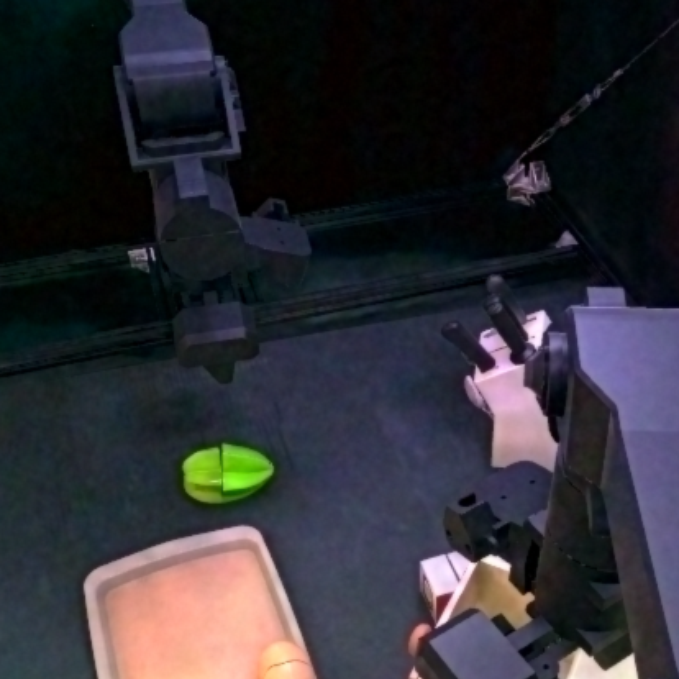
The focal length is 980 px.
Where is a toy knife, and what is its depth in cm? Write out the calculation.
Location: (483, 356)
Endpoints: (444, 323), (491, 370)
Span in the image = sqrt((491 - 444)**2 + (370 - 323)**2) = 66 px
Real span ~ 6.0 cm
Depth = focal length * real span / span in the image = 980 * 6.0 / 66 = 89.1 cm
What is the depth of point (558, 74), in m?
1.149
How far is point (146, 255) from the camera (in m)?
1.133
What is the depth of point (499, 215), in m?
1.240
